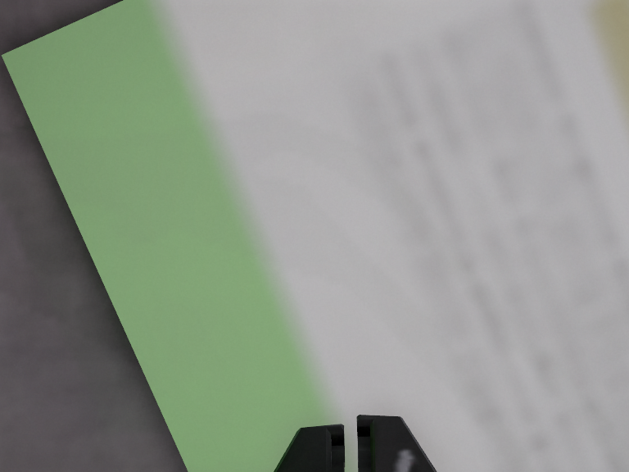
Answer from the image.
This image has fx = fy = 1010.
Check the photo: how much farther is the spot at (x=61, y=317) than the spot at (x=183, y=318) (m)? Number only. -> 0.028
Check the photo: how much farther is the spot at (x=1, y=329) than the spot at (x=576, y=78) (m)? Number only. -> 0.039
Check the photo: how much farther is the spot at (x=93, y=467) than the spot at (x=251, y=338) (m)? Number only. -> 0.033
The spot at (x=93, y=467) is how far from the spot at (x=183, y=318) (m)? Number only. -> 0.046
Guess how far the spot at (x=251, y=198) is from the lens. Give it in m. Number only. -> 0.131
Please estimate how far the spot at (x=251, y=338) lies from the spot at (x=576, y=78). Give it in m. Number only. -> 0.054
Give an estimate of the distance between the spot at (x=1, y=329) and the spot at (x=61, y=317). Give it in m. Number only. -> 0.010
